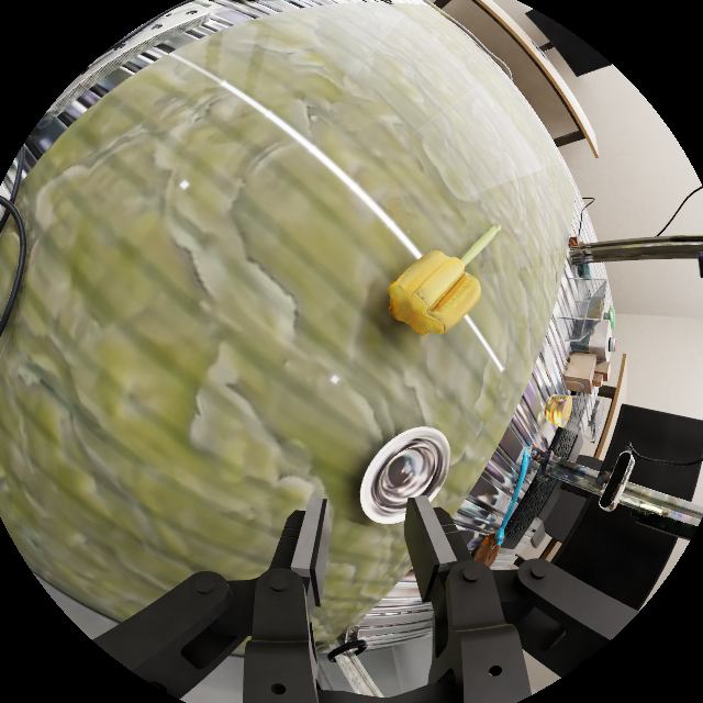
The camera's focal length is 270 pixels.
Distance between end-effector fingertips and the brush at pixel (488, 554)?
42.9 centimetres
closer to the fingers: point (390, 588) or point (481, 454)
point (481, 454)
fingers to point (452, 297) how far
15.9 centimetres
